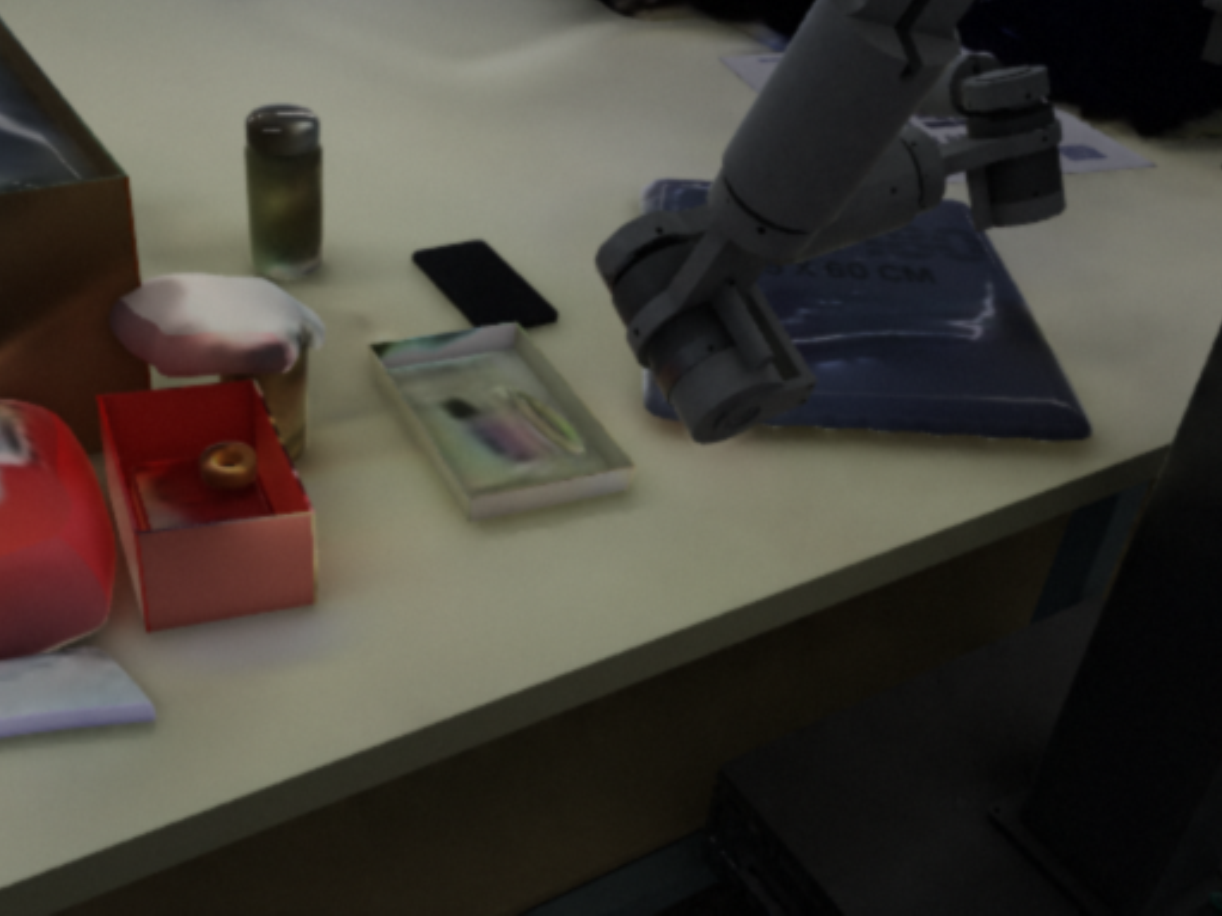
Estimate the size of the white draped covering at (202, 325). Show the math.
True size ≈ 15.8 cm
Opposite edges: (110, 325), (322, 325)
Size in the image = 322 - 110 = 212 px
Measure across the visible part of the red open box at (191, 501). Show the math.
True size ≈ 13.6 cm
Opposite edges: (114, 515), (301, 483)
Size in the image = √((301 - 114)² + (515 - 483)²) = 190 px
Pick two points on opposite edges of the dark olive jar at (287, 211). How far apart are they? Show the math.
True size ≈ 6.9 cm
Opposite edges: (249, 213), (322, 211)
Size in the image = √((322 - 249)² + (213 - 211)²) = 73 px
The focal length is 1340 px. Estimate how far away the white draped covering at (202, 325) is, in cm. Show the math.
Distance from the camera = focal length · true size / size in the image = 1340 · 15.8 / 212 = 99.9 cm
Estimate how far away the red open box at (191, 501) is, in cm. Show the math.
Distance from the camera = focal length · true size / size in the image = 1340 · 13.6 / 190 = 95.9 cm
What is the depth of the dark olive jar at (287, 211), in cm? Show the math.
Distance from the camera = focal length · true size / size in the image = 1340 · 6.9 / 73 = 126.7 cm
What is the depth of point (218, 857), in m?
1.405
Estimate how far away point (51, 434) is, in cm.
94.0
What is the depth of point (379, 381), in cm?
117.5
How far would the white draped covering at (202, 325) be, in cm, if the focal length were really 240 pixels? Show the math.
Distance from the camera = focal length · true size / size in the image = 240 · 15.8 / 212 = 17.9 cm
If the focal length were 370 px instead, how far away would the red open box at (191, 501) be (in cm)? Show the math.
Distance from the camera = focal length · true size / size in the image = 370 · 13.6 / 190 = 26.5 cm
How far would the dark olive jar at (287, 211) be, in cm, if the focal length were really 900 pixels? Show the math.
Distance from the camera = focal length · true size / size in the image = 900 · 6.9 / 73 = 85.1 cm
